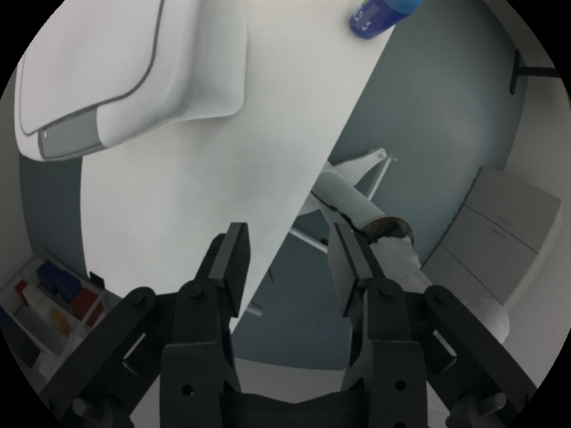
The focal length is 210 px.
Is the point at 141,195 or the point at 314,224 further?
the point at 314,224

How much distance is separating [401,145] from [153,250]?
1393mm

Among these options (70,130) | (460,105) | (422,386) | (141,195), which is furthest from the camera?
(460,105)

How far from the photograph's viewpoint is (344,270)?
73 millimetres

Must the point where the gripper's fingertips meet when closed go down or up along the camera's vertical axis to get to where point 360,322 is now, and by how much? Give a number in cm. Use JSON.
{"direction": "down", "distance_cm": 2.0}

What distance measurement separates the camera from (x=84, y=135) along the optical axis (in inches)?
3.07

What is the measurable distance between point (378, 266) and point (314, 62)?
1.369 feet

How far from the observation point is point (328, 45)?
1.067ft

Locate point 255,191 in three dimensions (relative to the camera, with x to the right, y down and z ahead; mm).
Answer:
(-64, -48, 443)

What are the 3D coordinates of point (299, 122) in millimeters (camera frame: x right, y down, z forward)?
(27, -180, 391)

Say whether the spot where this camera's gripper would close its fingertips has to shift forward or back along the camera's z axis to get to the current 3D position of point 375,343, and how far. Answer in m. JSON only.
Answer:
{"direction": "back", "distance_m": 0.058}

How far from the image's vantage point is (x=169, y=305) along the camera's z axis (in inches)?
2.16

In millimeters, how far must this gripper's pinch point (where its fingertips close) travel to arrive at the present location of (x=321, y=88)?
383

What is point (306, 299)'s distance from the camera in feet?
5.314

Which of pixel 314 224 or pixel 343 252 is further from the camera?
pixel 314 224

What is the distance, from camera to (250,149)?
40.7 cm

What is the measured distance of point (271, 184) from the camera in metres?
0.440

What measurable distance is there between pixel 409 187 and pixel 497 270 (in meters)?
0.898

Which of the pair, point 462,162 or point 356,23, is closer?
point 356,23

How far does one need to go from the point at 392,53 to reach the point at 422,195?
99.7cm

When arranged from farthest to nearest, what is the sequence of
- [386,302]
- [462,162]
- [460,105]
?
[462,162] > [460,105] > [386,302]

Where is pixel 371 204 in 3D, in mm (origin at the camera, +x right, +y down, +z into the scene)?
(284, -31, 660)

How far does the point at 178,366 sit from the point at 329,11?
0.532 metres

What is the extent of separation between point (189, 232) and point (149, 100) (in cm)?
43.9

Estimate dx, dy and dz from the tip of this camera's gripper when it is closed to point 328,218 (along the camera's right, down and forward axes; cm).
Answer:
(16.0, 0.4, 68.3)

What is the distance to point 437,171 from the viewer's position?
124.4 centimetres

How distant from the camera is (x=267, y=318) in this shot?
169.4 cm
